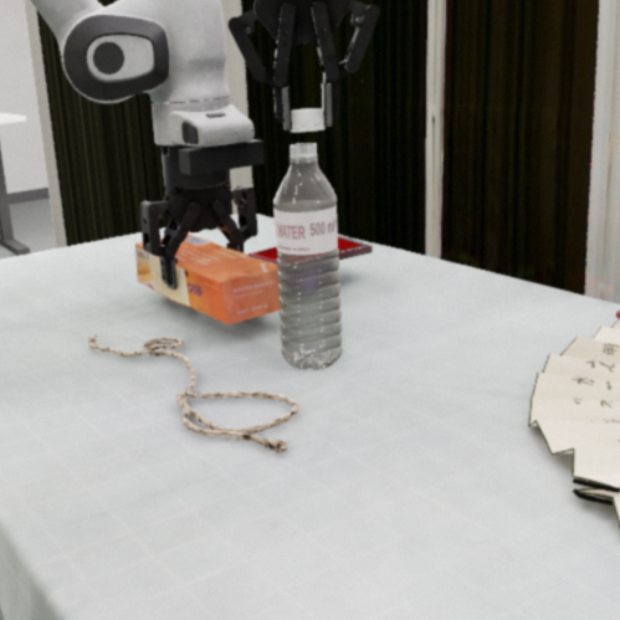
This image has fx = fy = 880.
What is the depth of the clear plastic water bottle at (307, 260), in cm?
82.9
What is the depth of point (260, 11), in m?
0.766
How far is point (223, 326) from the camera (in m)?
1.006
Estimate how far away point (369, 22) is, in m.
0.762
